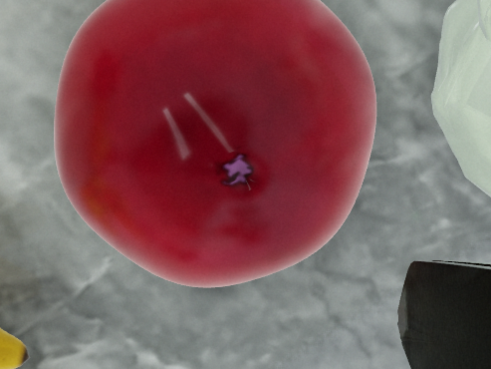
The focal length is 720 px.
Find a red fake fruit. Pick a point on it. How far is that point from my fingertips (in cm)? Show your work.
Where the fingertips would meet: pixel (118, 249), depth: about 10.2 cm
Red fake fruit: pixel (248, 136), depth: about 13.2 cm
Ahead = object depth - fingertip depth = 13.2 - 10.2 = 3.0 cm
Right of the fingertips: about 2.2 cm
Down from the fingertips: about -1.8 cm
Distance = sqrt(ahead^2 + right^2 + down^2) = sqrt(3.0^2 + 2.2^2 + (-1.8)^2) = 4.1 cm
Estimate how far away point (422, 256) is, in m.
0.219
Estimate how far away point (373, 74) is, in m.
0.200
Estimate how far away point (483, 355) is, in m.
0.084
